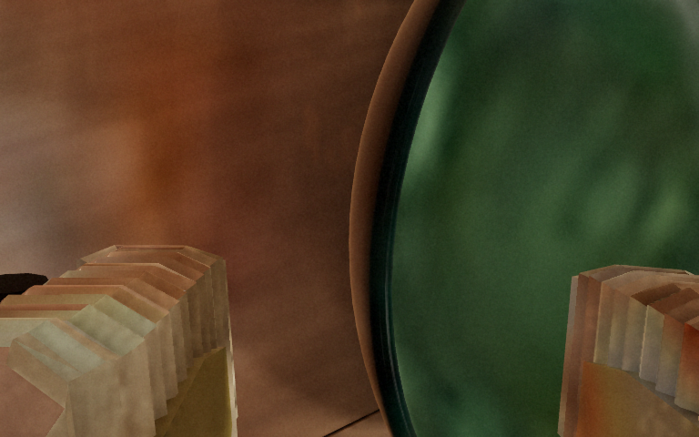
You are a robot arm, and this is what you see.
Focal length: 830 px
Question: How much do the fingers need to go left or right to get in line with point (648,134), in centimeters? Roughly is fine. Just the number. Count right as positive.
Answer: 8

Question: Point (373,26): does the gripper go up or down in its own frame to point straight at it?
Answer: up

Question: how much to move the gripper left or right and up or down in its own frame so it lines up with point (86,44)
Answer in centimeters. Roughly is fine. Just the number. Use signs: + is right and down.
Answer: -6, -4

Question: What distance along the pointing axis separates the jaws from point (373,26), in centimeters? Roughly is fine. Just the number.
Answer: 9

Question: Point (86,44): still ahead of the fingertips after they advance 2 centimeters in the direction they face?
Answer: yep

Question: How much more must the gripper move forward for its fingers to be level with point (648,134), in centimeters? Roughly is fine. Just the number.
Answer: 12

